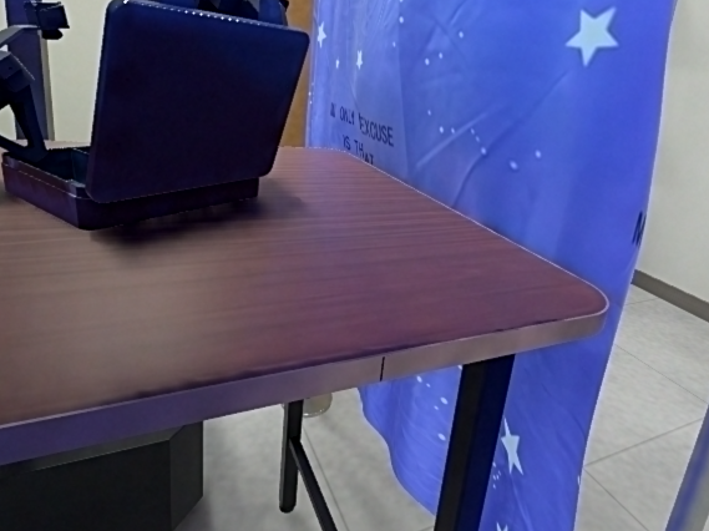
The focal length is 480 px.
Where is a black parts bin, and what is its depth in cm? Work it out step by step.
Pixel: (217, 109)
Opposite edges: (89, 230), (241, 17)
Span in the image = √((241 − 89)² + (230 − 17)²) = 262 px
Real span ≈ 20.8 cm
Distance from the camera = focal length × real span / span in the image = 480 × 20.8 / 262 = 38.1 cm
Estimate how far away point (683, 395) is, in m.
1.523
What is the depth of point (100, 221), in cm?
38.7
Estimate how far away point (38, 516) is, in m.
0.758
